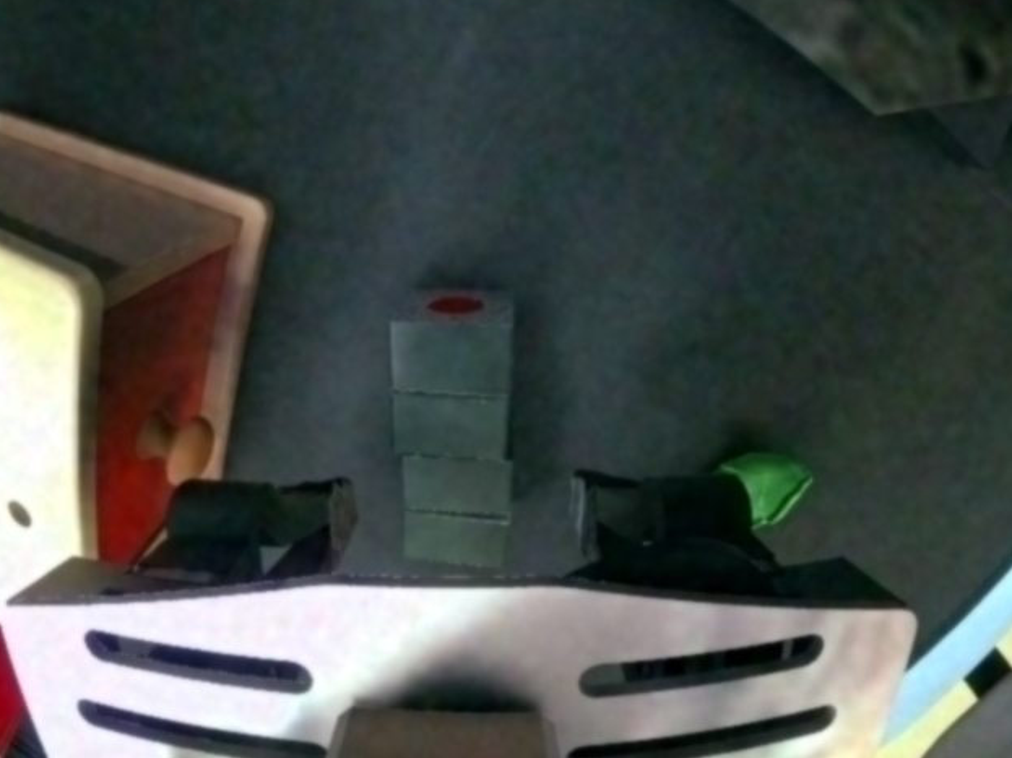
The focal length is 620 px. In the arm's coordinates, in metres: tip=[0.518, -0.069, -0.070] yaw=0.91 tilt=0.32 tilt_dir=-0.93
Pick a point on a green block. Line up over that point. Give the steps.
Green block: pixel (484, 486)
Where the gripper would land: (467, 479)
Gap right in the picture ≈ 0.006 m
Gap up in the picture ≈ -0.003 m
Picture right, in the arm's axes = (cos(yaw), sin(yaw)) = (cos(0.91), sin(0.91)) = (0.614, 0.790)
Picture up, in the arm's axes = (-sin(yaw), cos(yaw)) = (-0.790, 0.614)
Move = gap right × picture right + gap up × picture up = 0.006 × (0.614, 0.790) + (-0.003) × (-0.790, 0.614) = (0.006, 0.003) m
Target = tip + move = (0.518, -0.069) + (0.006, 0.003) = (0.524, -0.066) m
Length of the move = √(0.006² + 0.003²) = 0.007 m
Lined up before moving (within 0.02 m)? 0.007 < 0.02, so yes
